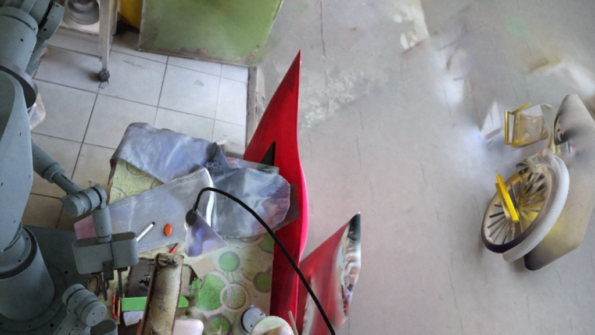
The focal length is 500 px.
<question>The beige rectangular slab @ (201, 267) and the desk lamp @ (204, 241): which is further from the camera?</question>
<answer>the beige rectangular slab</answer>
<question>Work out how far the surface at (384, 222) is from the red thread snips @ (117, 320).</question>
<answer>roughly 1.78 m</answer>
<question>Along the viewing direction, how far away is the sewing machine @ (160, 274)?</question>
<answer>roughly 1.29 m</answer>
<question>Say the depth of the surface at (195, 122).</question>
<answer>roughly 2.70 m</answer>
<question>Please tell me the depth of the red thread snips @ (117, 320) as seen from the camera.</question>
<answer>roughly 1.41 m</answer>
